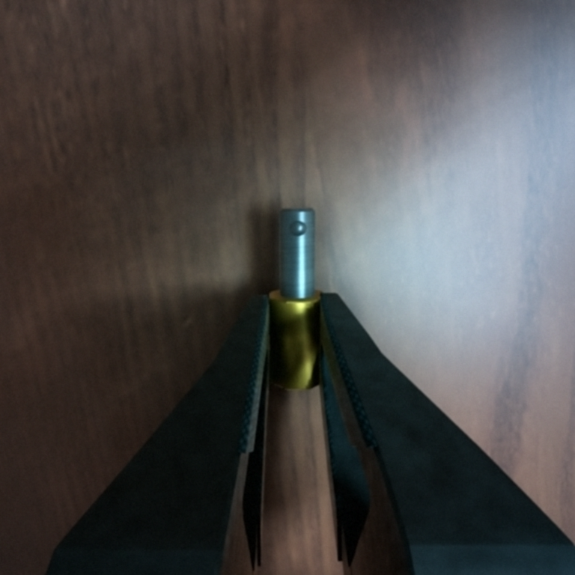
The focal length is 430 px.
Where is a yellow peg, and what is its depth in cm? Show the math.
Position in the image: (290, 338)
Opposite edges: (291, 389), (300, 207)
Apparent size = sqrt((300 - 291)^2 + (389 - 207)^2) = 182 px
True size ≈ 5.0 cm
Depth = focal length * true size / apparent size = 430 * 5.0 / 182 = 11.8 cm
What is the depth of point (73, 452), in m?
0.148
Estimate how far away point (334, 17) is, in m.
0.125
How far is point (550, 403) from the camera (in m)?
0.151
